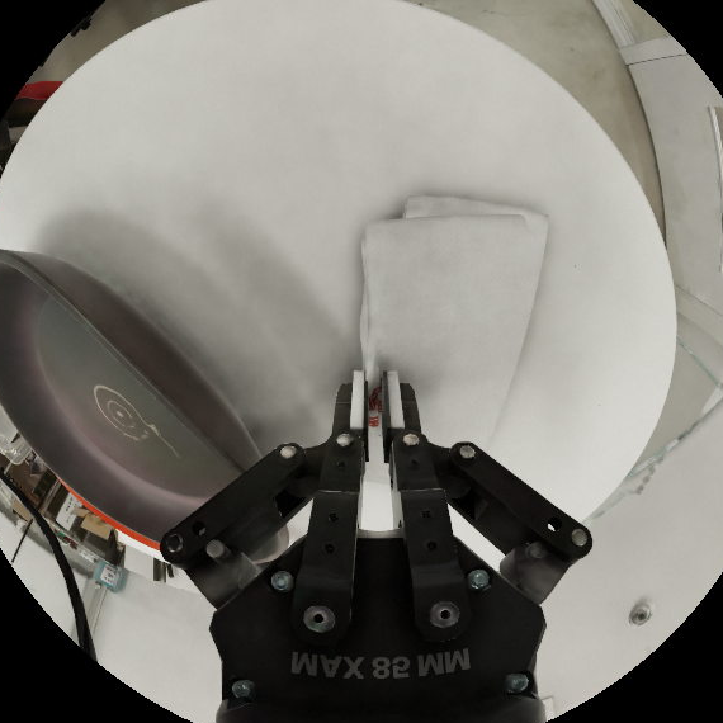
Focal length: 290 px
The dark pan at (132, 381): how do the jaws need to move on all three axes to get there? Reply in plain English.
0.161 meters left, 0.012 meters down and 0.008 meters forward from the fingertips.
